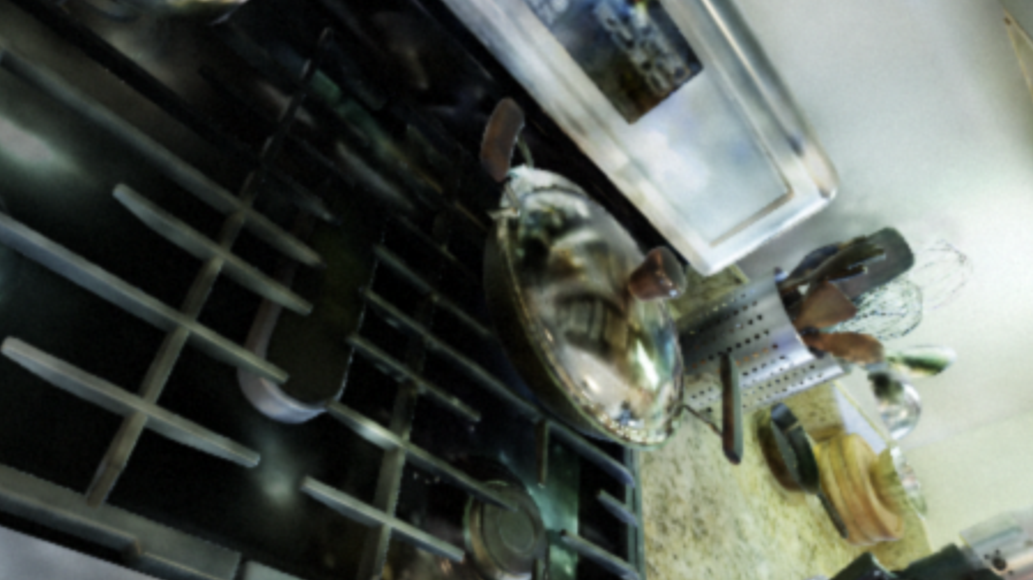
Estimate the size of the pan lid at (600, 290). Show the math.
True size: about 27.1 cm
Edges: (540, 170), (672, 434)
Size in pixels = sqrt((672 - 540)^2 + (434 - 170)^2) = 295 px
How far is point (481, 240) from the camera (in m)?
0.641
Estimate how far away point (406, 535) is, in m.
0.438
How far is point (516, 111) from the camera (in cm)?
54.5
